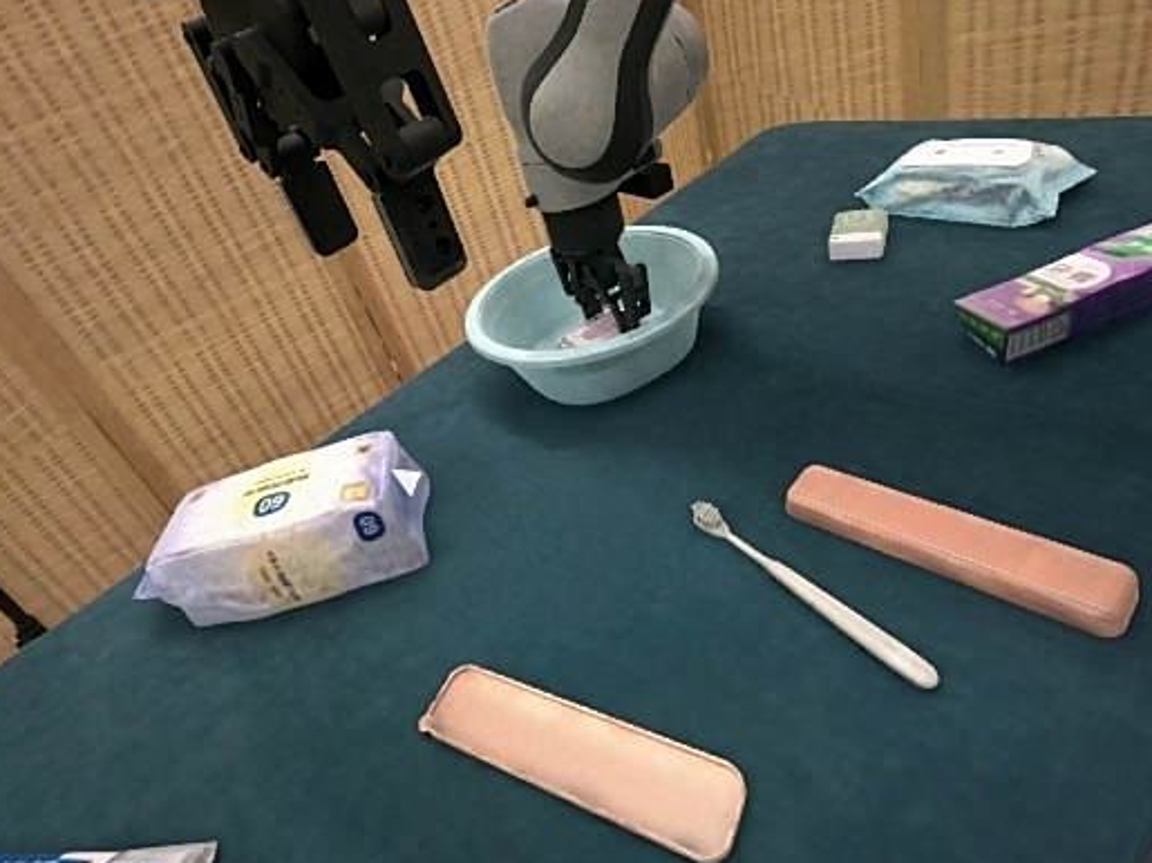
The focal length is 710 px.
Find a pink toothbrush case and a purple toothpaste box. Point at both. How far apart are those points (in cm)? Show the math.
Pink toothbrush case: at (877, 513), depth ≈ 47.0 cm
Purple toothpaste box: at (1027, 314), depth ≈ 55.1 cm
Difference in the image plane ≈ 21.2 cm
Depth difference = 55.1 - 47.0 = 8.1 cm
Distance = √(difference in the image plane² + depth difference²) = √(21.2² + 8.1²) = 22.7 cm
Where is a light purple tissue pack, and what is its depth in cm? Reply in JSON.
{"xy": [296, 555], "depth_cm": 55.8}
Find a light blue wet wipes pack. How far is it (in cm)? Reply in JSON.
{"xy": [980, 184], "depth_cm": 72.3}
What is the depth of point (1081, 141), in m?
0.811
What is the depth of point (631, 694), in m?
0.438
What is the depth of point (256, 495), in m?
0.600
